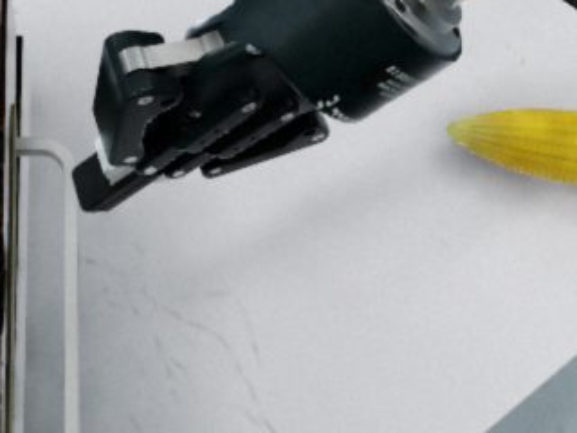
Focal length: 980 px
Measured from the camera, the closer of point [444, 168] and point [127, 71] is point [127, 71].
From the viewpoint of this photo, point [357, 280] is 0.664 metres away.
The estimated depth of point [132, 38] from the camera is 0.342 metres.
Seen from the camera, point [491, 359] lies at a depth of 0.670 metres.
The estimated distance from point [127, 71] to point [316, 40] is 0.067 metres.
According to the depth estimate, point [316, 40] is 0.331 metres from the camera.
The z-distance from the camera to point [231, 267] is 0.649 metres.
